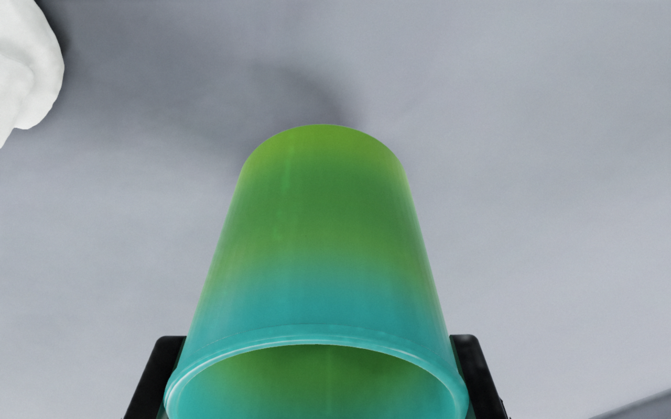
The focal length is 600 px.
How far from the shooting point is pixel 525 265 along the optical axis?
0.25 m

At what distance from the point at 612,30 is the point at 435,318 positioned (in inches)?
4.20

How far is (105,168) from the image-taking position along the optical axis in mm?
212

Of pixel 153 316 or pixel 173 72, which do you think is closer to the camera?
pixel 173 72

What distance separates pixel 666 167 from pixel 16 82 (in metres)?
0.21

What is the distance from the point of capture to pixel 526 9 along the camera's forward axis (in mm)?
171

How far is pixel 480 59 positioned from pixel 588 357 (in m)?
0.18

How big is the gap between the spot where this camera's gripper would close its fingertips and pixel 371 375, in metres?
0.02

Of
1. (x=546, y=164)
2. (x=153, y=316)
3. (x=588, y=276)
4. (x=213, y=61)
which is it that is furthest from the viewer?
(x=153, y=316)

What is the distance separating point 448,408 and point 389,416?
0.083 feet

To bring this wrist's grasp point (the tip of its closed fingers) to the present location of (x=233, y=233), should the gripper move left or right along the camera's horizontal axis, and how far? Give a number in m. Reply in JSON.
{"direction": "left", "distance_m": 0.020}

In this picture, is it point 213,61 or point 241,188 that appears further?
point 213,61

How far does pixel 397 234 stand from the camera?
5.53 inches

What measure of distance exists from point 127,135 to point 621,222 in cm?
18.4

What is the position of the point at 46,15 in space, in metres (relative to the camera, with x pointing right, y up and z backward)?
(-0.083, 0.056, -0.173)

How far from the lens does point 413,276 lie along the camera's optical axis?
0.13m

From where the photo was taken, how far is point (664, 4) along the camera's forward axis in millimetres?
170

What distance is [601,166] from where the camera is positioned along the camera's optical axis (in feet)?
0.69

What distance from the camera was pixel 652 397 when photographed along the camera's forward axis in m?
0.32

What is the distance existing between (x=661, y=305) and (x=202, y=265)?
0.20 meters

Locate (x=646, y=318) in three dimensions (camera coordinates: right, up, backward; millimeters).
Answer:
(141, -49, -272)

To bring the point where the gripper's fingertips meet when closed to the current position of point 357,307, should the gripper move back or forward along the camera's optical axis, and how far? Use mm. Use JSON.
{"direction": "back", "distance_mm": 40}

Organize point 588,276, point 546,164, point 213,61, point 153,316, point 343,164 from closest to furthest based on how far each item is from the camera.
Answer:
point 343,164 → point 213,61 → point 546,164 → point 588,276 → point 153,316

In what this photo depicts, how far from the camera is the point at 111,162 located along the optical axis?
0.21 metres

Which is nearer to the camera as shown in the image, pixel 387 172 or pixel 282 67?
pixel 387 172

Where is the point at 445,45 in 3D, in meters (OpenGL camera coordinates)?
(0.033, 0.049, -0.179)

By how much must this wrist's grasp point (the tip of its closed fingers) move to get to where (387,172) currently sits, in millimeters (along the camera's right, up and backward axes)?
(18, 46, -4)
